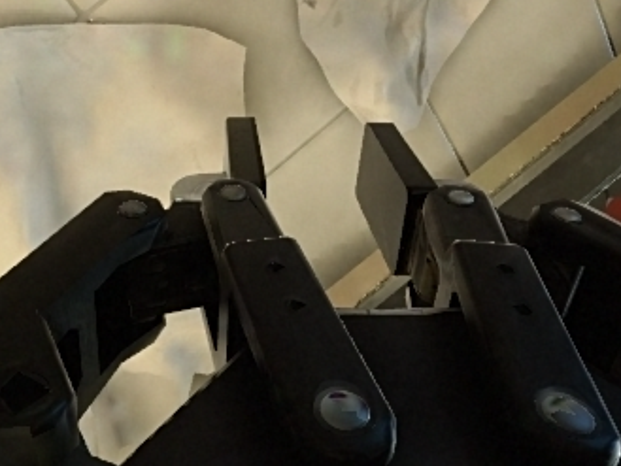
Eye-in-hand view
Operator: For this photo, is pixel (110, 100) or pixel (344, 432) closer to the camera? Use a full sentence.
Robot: Measured from the camera, the closer of pixel (110, 100) and pixel (344, 432) is pixel (344, 432).
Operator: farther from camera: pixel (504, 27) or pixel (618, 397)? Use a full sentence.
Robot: Given pixel (504, 27) and pixel (618, 397), the farther one from the lens is pixel (504, 27).
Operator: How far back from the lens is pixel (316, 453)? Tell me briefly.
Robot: The camera's distance to pixel (316, 453) comes out to 7.2 cm.
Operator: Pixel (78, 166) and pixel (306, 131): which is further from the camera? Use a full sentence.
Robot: As for pixel (78, 166) and pixel (306, 131), the farther away is pixel (306, 131).
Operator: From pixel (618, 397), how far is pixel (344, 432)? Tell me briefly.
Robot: distance from pixel (618, 397) to pixel (344, 432) is roughly 4.3 cm
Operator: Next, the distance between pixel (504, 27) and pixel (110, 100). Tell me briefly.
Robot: The distance of pixel (504, 27) from pixel (110, 100) is about 20.6 cm.
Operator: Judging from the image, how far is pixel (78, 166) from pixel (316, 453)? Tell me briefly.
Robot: The distance from pixel (78, 166) to pixel (316, 453) is 23.2 cm.
